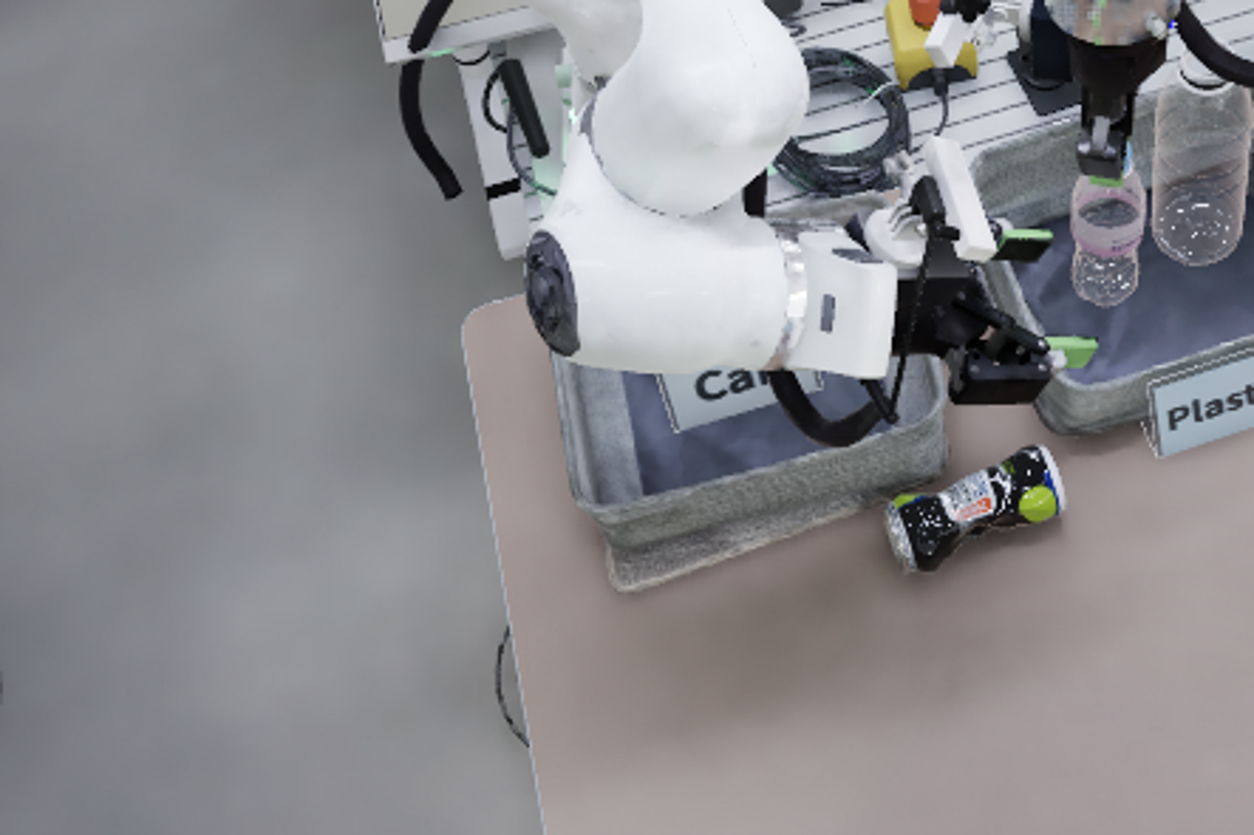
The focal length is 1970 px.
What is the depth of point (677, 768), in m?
1.390
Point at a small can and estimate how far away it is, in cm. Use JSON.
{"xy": [952, 513], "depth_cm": 143.2}
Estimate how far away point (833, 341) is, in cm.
109.2
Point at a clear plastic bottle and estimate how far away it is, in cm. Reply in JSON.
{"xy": [1094, 208], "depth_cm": 140.9}
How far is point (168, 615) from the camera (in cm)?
244.7
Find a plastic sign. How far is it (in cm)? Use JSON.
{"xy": [1204, 414], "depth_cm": 147.9}
